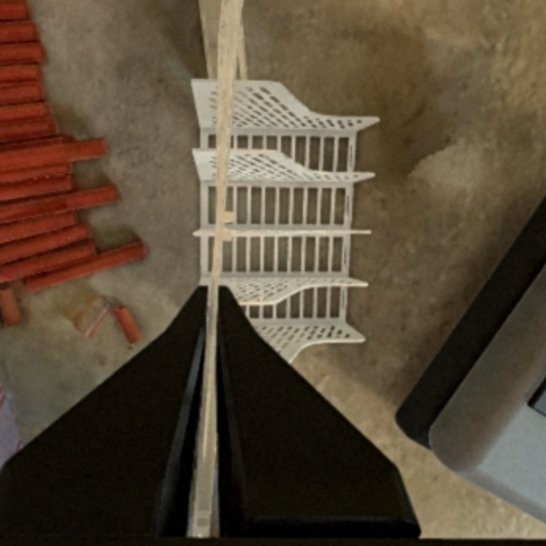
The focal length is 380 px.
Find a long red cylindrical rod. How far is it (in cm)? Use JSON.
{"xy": [119, 254], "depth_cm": 62.1}
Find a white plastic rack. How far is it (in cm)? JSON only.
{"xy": [295, 130], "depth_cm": 61.6}
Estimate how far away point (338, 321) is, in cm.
67.4
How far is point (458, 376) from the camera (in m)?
0.582
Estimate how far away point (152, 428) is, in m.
0.050
